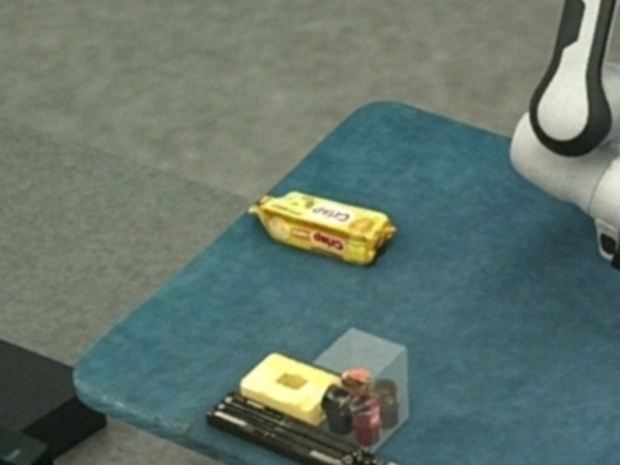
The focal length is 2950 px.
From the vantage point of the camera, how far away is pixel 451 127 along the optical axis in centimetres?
414.6

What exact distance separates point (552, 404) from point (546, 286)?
0.778 ft

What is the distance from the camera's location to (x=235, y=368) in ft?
12.355

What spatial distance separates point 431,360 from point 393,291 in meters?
0.154

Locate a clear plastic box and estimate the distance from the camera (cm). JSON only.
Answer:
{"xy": [388, 410], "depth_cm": 360.2}

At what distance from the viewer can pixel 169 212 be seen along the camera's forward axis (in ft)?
17.548

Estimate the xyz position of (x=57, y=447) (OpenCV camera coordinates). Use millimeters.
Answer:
(-411, 350, 4819)

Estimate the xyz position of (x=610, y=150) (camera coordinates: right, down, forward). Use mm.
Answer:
(368, -101, 3612)

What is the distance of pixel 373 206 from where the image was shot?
4.014 metres

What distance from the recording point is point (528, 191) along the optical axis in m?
4.007

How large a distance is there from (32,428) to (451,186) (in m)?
1.038

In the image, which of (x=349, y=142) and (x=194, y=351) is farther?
(x=349, y=142)

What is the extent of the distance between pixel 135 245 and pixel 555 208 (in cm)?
145.7

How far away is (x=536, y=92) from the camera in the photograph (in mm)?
3538

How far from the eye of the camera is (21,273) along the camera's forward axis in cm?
524.4

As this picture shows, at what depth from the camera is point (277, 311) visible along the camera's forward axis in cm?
385.0

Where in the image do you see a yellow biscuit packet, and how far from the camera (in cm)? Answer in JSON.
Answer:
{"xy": [293, 219], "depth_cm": 392.8}
